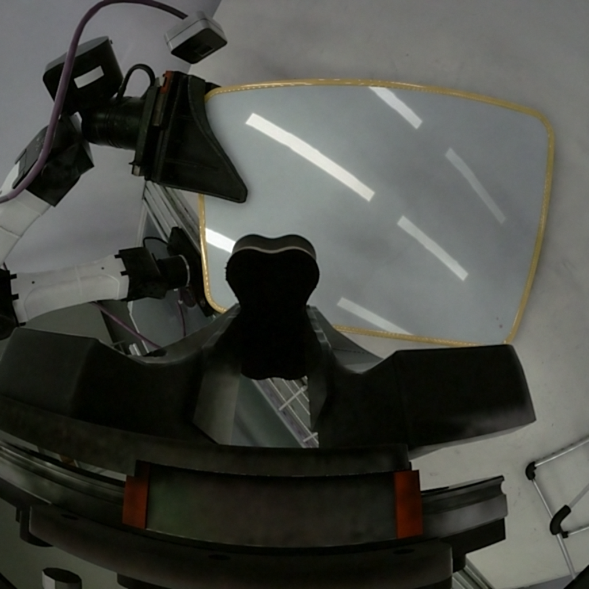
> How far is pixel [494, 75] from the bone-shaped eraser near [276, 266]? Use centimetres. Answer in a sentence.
The real-world distance between pixel [494, 75] and the bone-shaped eraser near [276, 266] is approximately 27.1 cm.
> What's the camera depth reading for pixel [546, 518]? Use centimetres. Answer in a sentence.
Along the camera's viewing axis, pixel [546, 518] is 19.8 cm out.
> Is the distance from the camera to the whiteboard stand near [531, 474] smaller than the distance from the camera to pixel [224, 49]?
yes
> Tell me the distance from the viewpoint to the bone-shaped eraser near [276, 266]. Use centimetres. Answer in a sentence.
The z-distance from the camera to the bone-shaped eraser near [276, 266] is 12.0 cm.
